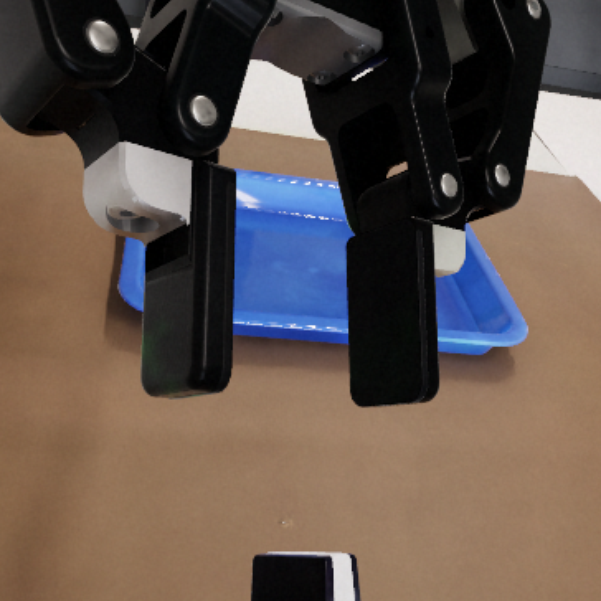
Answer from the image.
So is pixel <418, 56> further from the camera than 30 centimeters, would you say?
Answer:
No
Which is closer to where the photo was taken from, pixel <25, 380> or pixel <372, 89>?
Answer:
Pixel <372, 89>
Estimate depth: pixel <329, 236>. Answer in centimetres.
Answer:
Approx. 77 centimeters
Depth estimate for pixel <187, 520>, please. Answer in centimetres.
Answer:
Approx. 46 centimeters
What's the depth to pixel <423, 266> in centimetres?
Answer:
Approx. 16 centimeters
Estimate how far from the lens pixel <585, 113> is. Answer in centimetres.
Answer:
Approx. 130 centimeters
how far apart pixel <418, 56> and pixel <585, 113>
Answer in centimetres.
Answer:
Approx. 125 centimeters
